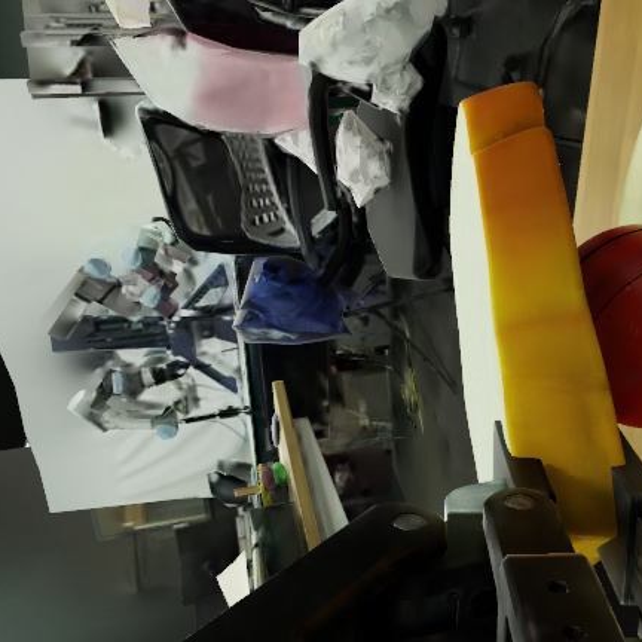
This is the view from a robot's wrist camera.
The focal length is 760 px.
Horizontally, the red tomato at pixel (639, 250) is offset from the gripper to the right.
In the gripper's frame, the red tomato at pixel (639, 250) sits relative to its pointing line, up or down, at 4.1 cm up.
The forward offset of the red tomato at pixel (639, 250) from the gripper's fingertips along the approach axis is 4.5 cm.
